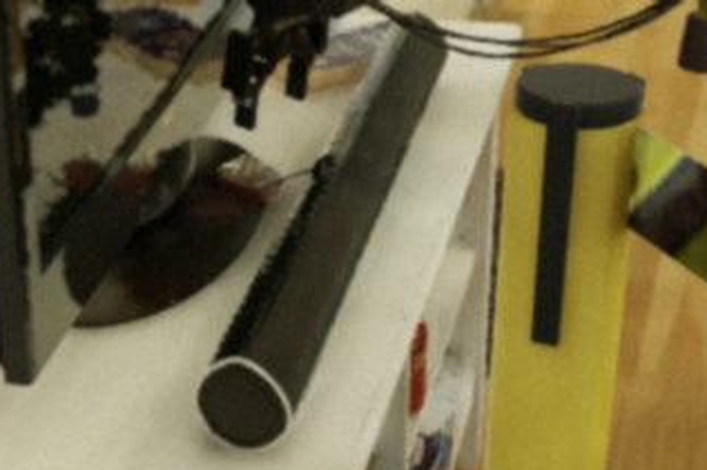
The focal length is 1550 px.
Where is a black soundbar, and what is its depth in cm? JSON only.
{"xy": [288, 326], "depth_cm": 121.1}
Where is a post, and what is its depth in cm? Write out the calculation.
Pixel: (529, 397)
Edge pixels: (490, 384), (612, 394)
Size in the image = sqrt((612 - 490)**2 + (394 - 384)**2) = 122 px
Actual size ~ 6.3 cm
Depth = focal length * actual size / size in the image = 1550 * 6.3 / 122 = 80.0 cm
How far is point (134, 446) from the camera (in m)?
1.207
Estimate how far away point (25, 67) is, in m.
1.114
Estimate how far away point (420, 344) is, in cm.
171.0
